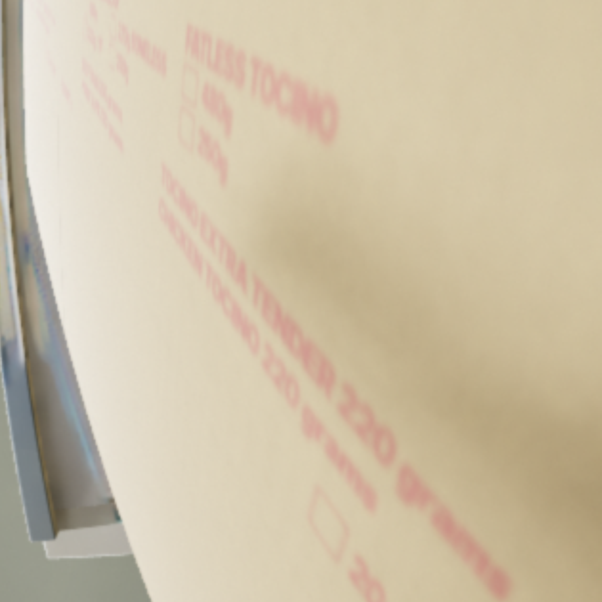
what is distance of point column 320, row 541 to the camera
88 millimetres
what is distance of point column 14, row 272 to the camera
625 millimetres
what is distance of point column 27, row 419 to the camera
613 millimetres
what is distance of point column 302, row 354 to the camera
85 millimetres
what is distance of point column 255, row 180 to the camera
90 millimetres
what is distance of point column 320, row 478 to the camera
86 millimetres
